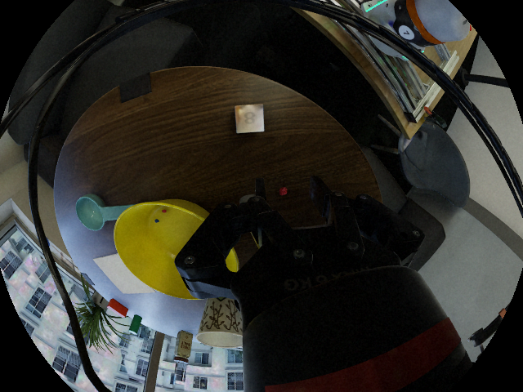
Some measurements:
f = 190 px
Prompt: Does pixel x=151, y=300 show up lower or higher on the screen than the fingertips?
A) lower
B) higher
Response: A

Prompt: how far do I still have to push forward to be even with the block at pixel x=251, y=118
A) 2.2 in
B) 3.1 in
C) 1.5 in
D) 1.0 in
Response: C

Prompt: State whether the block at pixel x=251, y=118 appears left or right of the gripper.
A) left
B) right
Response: A

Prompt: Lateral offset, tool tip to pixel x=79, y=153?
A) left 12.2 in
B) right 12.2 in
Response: A

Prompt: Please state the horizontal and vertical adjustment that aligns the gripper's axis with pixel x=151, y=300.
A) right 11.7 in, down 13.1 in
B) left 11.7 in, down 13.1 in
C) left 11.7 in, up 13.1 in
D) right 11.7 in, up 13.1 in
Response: B

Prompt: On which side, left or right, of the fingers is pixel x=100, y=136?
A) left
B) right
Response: A

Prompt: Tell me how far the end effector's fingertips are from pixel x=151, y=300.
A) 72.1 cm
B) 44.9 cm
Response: B

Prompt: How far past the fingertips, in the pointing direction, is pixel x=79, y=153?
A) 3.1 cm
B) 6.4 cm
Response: B

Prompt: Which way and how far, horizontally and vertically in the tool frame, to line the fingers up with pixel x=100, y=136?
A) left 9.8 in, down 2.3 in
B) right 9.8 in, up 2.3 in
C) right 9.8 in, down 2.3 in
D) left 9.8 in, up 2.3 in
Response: D

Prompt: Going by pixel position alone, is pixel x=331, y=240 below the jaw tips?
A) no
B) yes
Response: B

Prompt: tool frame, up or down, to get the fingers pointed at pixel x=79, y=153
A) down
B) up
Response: B

